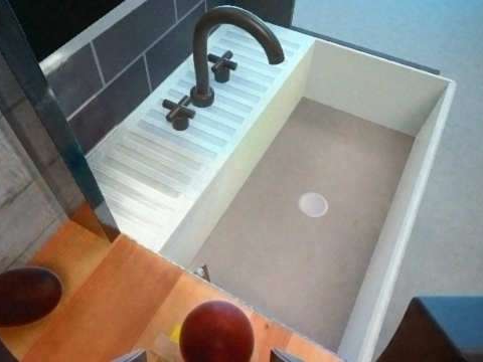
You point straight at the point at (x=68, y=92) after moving 11.4 cm left and 6.5 cm up.
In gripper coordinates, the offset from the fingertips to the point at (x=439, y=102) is 26.1 cm right, 2.7 cm up and 32.2 cm forward.
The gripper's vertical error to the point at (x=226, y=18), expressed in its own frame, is 11.8 cm up.
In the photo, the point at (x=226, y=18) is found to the right of the gripper.
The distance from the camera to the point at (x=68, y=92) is 30.1 cm.
